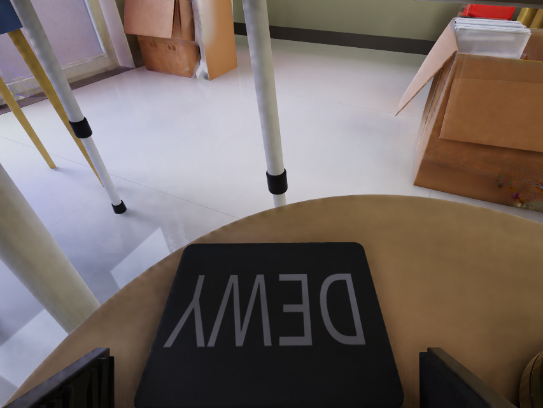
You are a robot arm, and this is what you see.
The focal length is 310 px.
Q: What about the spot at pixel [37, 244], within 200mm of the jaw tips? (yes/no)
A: yes
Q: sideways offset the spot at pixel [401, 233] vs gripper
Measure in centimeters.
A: 6.2 to the right
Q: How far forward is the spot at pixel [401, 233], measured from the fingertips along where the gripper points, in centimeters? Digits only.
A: 6.2
